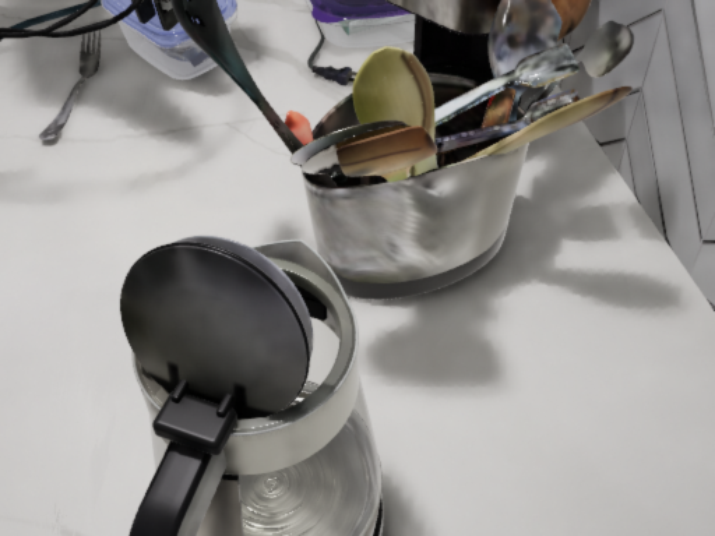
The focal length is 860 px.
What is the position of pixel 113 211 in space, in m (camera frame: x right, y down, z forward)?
(-0.247, -0.057, 0.875)

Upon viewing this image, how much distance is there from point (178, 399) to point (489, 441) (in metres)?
0.329

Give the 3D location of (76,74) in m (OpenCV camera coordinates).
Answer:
(-0.336, -0.231, 1.031)

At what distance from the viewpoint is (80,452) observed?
692 millimetres

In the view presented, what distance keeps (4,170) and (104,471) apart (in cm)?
39.5

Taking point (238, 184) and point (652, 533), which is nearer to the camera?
point (652, 533)

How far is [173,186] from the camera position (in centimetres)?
89.9

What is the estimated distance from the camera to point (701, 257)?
2.575ft

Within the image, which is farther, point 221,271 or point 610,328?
point 610,328

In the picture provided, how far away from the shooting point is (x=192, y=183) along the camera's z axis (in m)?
0.902

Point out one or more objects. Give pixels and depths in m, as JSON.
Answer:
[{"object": "metal fork", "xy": [63, 116], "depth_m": 0.974}, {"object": "wooden spoon", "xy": [567, 115], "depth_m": 0.627}, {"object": "glass pitcher", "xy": [235, 454], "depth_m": 0.456}, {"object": "black spoon", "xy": [221, 49], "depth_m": 0.660}, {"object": "flat wooden turner", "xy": [394, 165], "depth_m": 0.597}]

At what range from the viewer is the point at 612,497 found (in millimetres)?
661

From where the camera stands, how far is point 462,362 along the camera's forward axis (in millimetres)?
747

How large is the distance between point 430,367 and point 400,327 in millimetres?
51

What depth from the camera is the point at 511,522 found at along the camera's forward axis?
2.128 ft

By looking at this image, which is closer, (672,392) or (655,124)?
(672,392)

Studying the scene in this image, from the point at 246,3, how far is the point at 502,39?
50.1 centimetres

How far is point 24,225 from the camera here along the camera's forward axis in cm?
86.3
